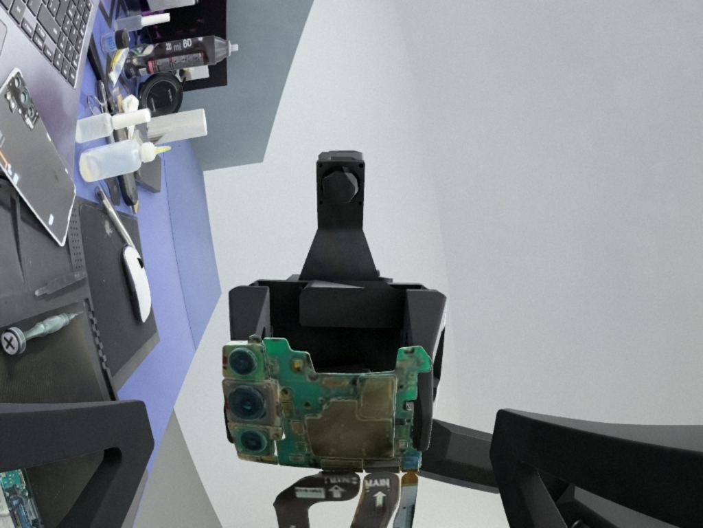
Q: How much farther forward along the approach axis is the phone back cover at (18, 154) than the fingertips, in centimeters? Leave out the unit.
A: 9.7
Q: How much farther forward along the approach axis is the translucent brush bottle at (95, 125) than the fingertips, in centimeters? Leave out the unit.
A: 22.5
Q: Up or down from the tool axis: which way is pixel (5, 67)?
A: up
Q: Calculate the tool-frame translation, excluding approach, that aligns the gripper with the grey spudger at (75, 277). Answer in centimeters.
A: left: 23.1 and up: 1.0
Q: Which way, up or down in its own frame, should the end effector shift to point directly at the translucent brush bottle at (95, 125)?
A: up
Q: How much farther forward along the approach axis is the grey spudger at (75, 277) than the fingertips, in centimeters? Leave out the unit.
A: 17.1
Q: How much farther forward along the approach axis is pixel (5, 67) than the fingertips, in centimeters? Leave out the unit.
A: 7.0
